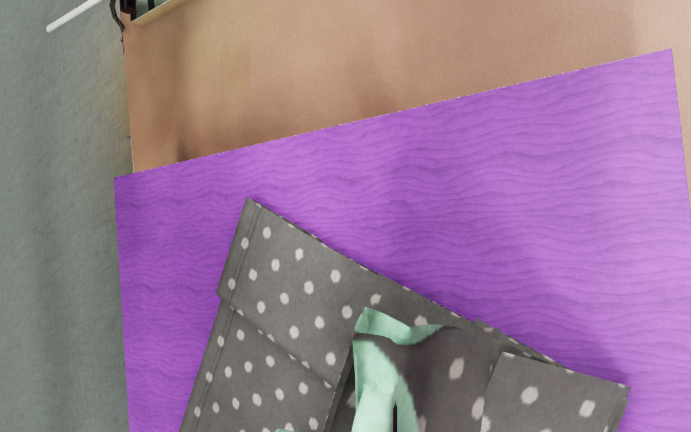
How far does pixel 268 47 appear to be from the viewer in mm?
508

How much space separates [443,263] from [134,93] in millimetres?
551

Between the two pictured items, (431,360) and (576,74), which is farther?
(576,74)

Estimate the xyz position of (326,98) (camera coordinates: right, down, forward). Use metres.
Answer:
(-0.017, -0.117, 0.462)

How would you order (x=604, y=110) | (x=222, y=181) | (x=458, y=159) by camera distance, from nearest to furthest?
1. (x=604, y=110)
2. (x=458, y=159)
3. (x=222, y=181)

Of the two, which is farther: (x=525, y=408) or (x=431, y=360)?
(x=525, y=408)

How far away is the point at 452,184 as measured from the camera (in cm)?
27.4

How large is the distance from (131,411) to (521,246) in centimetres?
42.9

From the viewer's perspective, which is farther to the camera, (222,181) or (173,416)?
(173,416)

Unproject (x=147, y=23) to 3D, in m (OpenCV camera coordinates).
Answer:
(-0.255, -0.254, 0.640)

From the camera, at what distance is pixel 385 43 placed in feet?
1.371

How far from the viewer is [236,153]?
38.9 centimetres

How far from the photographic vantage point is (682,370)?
20.4cm

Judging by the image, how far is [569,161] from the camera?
0.232m

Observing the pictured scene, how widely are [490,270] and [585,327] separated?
0.058m

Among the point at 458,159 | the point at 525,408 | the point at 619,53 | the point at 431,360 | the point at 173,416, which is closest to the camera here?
the point at 431,360

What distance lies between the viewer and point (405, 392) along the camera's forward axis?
156 mm

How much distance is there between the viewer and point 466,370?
18.3cm

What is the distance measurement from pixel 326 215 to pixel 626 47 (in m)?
0.241

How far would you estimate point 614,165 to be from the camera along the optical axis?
21.9 centimetres

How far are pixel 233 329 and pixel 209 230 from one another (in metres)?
0.086

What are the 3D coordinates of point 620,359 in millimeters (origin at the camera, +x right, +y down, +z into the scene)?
(140, 73, 220)

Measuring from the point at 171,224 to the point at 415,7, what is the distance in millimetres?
294
